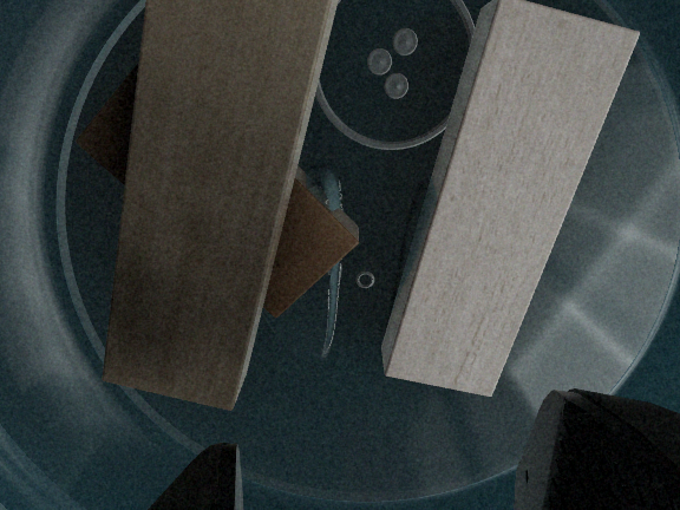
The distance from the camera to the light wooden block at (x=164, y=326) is 3.7 inches.
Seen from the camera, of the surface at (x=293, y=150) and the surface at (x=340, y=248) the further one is the surface at (x=340, y=248).
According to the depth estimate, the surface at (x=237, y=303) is 3.6 inches from the camera.
